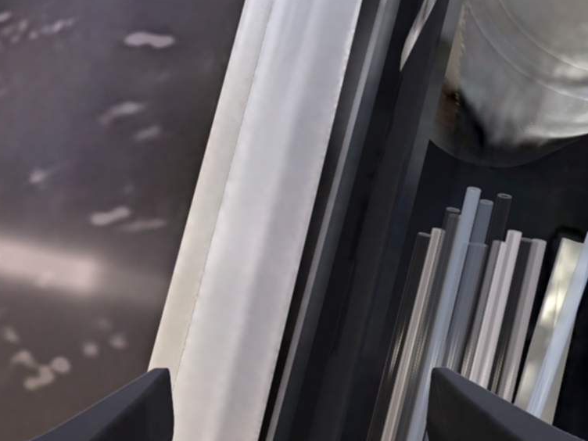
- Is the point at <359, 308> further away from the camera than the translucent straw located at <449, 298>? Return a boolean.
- False
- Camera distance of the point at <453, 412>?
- 3.4 inches.
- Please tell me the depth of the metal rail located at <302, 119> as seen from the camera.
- 9.4 inches.
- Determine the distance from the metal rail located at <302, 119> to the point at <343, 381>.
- 4.7 inches.
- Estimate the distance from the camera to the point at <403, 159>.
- 6.6 inches.
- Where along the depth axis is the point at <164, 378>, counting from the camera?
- 3.8 inches.
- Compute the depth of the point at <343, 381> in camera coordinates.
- 6.7 inches.
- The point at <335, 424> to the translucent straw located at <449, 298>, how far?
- 3.8 inches.
